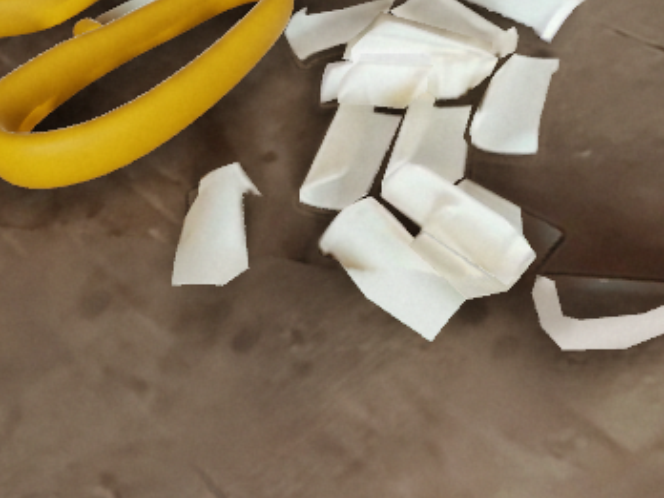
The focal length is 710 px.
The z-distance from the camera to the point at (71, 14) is 174 millimeters.
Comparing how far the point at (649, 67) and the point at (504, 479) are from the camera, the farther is the point at (649, 67).
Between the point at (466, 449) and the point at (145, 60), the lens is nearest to the point at (466, 449).
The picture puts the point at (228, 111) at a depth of 155 millimeters.
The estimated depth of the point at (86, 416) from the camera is 114 millimeters.
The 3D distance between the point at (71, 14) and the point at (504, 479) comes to 146 millimeters.
